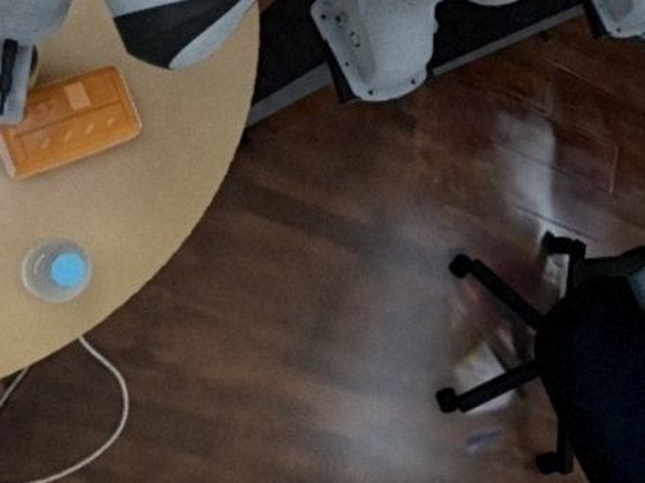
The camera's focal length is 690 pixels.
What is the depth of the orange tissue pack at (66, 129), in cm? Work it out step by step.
Physical size ≈ 9.7 cm
Endpoints: (50, 83), (77, 158)
Size in pixels = √((77 − 50)² + (158 − 83)²) = 80 px
Depth = focal length × physical size / size in pixels = 690 × 9.7 / 80 = 83.7 cm
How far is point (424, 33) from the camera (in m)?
0.99
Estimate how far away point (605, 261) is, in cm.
158.6
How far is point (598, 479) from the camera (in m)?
1.51
